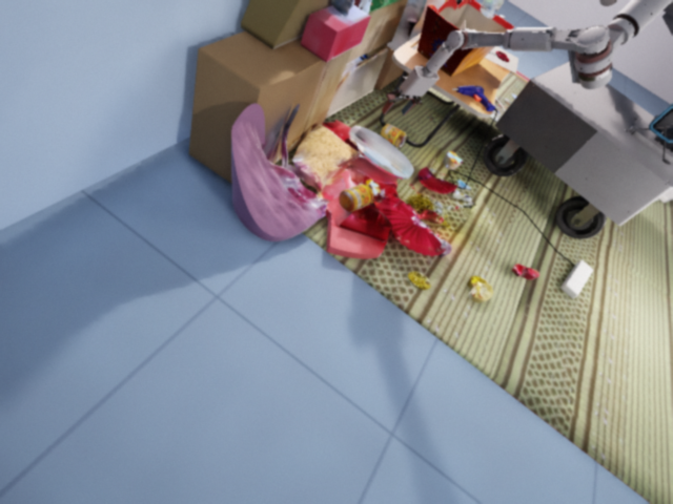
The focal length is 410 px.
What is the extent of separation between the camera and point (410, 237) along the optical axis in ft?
3.997

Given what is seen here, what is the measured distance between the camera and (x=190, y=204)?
42.07 inches

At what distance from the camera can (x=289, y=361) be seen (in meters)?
0.906

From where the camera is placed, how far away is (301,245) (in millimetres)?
1117

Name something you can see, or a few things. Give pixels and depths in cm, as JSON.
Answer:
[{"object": "gold ornament", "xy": [482, 285], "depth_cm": 123.2}, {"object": "yellow drink can", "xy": [392, 132], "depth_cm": 154.2}, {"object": "white disc", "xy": [400, 164], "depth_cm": 146.1}, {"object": "red packaging", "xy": [368, 221], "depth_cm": 118.0}]

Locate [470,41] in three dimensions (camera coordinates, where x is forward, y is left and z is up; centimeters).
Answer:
(113.2, -37.4, 58.9)

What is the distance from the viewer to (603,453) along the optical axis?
1052mm

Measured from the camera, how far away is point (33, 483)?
0.639 metres

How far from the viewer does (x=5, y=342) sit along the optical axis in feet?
2.422

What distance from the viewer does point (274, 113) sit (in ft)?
3.437

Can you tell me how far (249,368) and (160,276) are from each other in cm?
29.2

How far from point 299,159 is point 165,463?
85.6cm

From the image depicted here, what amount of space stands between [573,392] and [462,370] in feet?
1.181

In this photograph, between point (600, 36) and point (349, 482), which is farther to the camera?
point (600, 36)

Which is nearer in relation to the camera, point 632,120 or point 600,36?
point 600,36

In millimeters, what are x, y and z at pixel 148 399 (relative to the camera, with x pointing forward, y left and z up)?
(765, 354, -279)

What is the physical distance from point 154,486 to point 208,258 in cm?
48.7

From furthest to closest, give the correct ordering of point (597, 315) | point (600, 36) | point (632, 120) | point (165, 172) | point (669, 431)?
point (632, 120) > point (597, 315) > point (669, 431) > point (165, 172) > point (600, 36)
